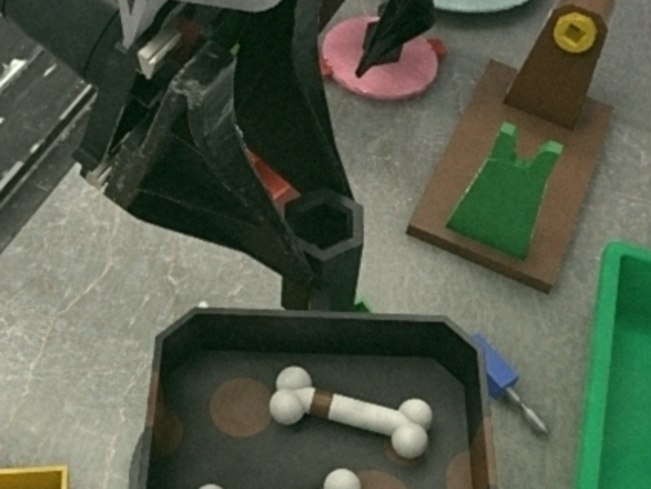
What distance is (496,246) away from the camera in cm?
77.4

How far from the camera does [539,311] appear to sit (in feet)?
2.507

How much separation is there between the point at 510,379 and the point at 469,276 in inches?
4.06

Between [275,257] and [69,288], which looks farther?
[69,288]

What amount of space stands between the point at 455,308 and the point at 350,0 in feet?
1.179

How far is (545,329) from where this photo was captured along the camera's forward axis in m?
0.754

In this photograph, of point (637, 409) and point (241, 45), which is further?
point (637, 409)

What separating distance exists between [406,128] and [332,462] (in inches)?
20.11

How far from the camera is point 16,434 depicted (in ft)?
2.097

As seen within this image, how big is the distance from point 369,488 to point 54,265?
1.330 ft

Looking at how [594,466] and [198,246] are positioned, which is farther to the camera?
[198,246]

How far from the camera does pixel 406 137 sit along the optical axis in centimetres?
85.7

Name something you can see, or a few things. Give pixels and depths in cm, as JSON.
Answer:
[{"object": "brown stand", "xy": [525, 120], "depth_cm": 87.1}]

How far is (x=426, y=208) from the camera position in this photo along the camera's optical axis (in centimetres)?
79.1

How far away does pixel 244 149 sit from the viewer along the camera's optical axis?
0.350 metres

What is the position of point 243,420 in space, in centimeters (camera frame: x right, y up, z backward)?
(-3.3, -7.0, -40.0)

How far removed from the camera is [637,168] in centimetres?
87.6

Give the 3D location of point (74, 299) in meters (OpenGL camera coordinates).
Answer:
(-0.179, -0.039, -0.708)
